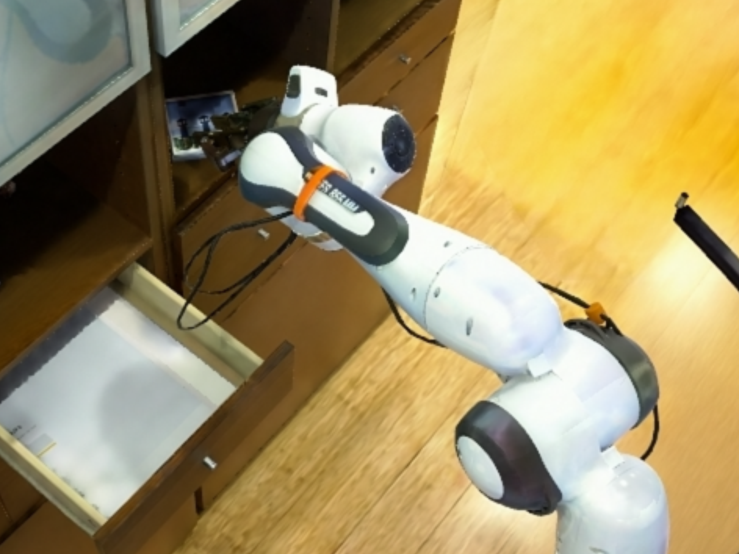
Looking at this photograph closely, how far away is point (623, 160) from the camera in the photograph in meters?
3.13

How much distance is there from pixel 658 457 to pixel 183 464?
1547mm

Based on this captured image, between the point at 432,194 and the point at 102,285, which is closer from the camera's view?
the point at 102,285

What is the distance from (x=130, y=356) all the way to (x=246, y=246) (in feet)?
0.99

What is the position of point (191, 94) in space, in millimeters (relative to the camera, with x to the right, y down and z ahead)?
(-266, -273, 1702)

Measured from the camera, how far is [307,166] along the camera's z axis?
4.062 feet

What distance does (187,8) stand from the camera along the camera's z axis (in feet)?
4.16

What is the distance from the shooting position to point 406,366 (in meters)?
2.73

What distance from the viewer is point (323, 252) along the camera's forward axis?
2119 mm

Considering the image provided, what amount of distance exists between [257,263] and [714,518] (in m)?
1.32

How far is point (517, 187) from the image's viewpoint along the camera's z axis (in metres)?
3.05

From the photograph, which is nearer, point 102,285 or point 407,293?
point 407,293

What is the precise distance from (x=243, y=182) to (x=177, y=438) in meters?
0.42

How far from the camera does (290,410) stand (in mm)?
2570

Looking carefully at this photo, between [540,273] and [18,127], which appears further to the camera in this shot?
[540,273]

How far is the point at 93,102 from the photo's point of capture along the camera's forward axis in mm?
1216

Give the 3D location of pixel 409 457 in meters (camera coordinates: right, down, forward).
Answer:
(0.090, 0.408, 2.607)

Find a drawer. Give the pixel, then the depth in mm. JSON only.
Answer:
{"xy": [238, 365], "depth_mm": 1577}
